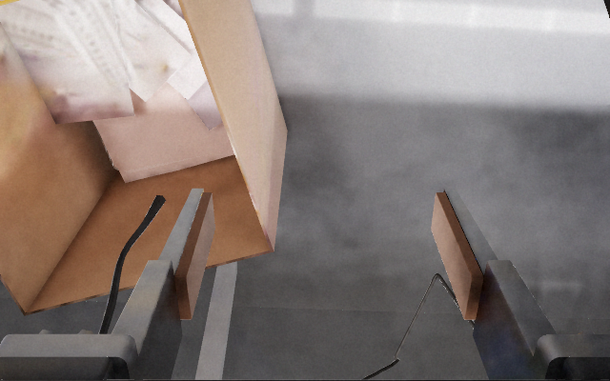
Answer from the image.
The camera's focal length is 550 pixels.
<question>which one closer to camera, the spot at pixel (x=31, y=196) or the spot at pixel (x=282, y=370)?</question>
<answer>the spot at pixel (x=31, y=196)</answer>
<question>In terms of distance to the camera, which is greater: the spot at pixel (x=193, y=268) or the spot at pixel (x=111, y=108)?</question>
<answer>the spot at pixel (x=111, y=108)</answer>
<question>For this image, determine the depth of the spot at pixel (x=515, y=363). In metres, please.</question>
<answer>~0.123 metres</answer>
<question>What's the distance to the spot at pixel (x=342, y=250) from the camera position, in metres?</question>
<answer>~1.223 metres</answer>
<question>Where along the depth axis is the spot at pixel (x=572, y=161), counting from the camera, in metres?</question>
<answer>~1.124 metres</answer>
